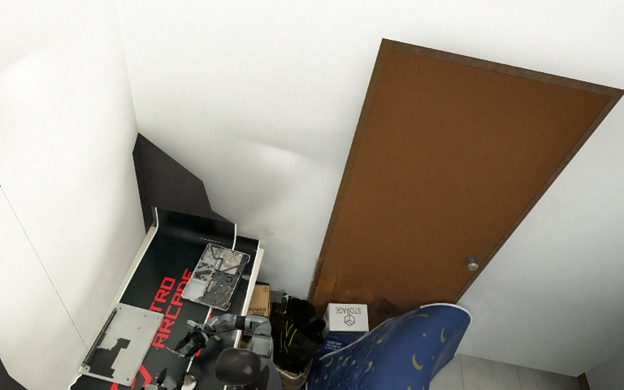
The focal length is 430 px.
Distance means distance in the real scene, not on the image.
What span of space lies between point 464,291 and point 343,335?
741 millimetres

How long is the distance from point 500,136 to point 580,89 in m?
0.29

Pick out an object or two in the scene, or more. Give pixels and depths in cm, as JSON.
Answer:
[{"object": "silver laptop bottom cover", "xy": [137, 331], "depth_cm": 184.7}, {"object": "opened laptop chassis", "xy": [216, 296], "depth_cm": 199.3}]

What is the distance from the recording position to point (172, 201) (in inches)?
81.75

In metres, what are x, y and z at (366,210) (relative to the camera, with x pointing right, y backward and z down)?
(0.250, -1.983, 0.073)

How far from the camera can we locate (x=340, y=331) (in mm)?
2451

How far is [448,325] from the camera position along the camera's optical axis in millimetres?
2321

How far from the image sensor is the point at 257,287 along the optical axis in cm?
223.5

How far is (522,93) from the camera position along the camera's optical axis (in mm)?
1466

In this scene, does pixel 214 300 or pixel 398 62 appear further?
pixel 214 300

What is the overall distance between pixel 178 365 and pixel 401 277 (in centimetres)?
120.0

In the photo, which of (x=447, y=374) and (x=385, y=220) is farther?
(x=447, y=374)

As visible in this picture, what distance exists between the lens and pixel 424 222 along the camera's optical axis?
6.512 feet

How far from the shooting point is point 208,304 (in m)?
1.97

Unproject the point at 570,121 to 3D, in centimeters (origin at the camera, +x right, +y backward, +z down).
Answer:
(91.6, -151.7, -26.0)

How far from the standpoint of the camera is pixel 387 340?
2.28 m

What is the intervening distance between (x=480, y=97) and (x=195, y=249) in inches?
58.79
